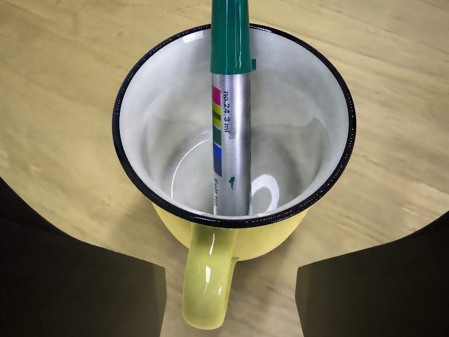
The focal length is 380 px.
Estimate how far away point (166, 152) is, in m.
0.216
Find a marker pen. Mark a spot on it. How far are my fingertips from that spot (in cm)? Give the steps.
Where the fingertips would meet: pixel (231, 281), depth ≈ 11.3 cm
Marker pen: pixel (234, 99), depth ≈ 16.5 cm
Ahead = object depth − fingertip depth = 16.5 − 11.3 = 5.2 cm
Right of the fingertips ≈ 0.2 cm
Down from the fingertips ≈ -6.3 cm
Straight-line distance = √(ahead² + right² + down²) = √(5.2² + 0.2² + (-6.3)²) = 8.2 cm
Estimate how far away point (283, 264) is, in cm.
21.1
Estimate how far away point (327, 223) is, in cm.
22.1
